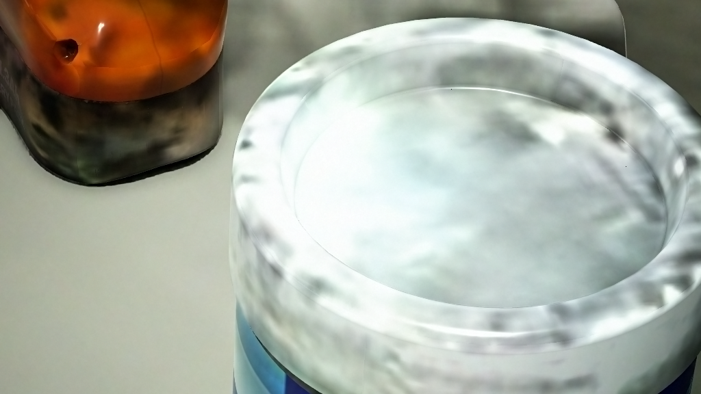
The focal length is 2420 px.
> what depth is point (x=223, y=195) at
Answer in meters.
Approx. 0.823m
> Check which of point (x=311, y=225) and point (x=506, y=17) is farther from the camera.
Point (x=506, y=17)
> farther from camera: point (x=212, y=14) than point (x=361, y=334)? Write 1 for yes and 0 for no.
1
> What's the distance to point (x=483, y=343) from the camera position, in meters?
Approx. 0.476m
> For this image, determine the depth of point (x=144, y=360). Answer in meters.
Approx. 0.763m
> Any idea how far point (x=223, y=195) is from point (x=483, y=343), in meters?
Approx. 0.355m
